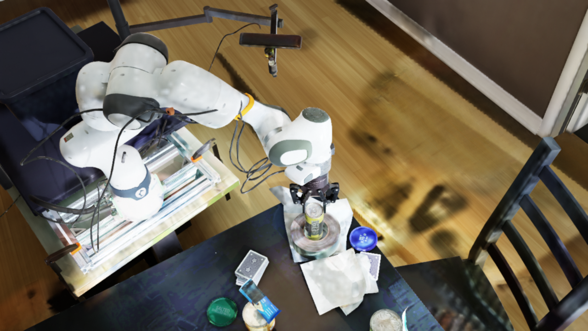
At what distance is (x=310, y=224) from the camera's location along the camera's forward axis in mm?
1568

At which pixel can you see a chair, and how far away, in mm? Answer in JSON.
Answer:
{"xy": [456, 308], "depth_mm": 1806}

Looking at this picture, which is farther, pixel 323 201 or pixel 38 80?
pixel 38 80

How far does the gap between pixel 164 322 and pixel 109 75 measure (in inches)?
29.17

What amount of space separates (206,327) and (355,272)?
456 millimetres

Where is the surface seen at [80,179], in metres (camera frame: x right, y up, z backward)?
(-0.586, -0.037, -1.470)

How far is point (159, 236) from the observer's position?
1.668m

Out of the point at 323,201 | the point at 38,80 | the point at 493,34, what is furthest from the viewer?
the point at 493,34

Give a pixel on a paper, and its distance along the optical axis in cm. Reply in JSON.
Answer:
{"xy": [325, 276], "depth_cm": 157.3}

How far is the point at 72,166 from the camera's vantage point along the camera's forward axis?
1.826m

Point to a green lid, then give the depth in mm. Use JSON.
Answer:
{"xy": [223, 314], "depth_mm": 1529}

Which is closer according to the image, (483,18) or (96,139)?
(96,139)

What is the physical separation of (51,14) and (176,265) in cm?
108.9

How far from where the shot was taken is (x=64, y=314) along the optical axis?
1566 millimetres

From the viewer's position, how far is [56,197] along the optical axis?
1746mm

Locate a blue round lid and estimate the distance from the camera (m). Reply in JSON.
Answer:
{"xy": [363, 239], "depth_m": 1.655}

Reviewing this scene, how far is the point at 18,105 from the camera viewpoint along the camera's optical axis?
5.784 feet

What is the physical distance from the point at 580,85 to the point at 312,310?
189.9 cm

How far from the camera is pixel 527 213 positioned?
161.4cm

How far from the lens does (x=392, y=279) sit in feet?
5.157

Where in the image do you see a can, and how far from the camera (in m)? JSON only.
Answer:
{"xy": [312, 227], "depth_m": 1.582}

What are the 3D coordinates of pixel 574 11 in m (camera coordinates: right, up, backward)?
(1.245, 0.681, -2.379)
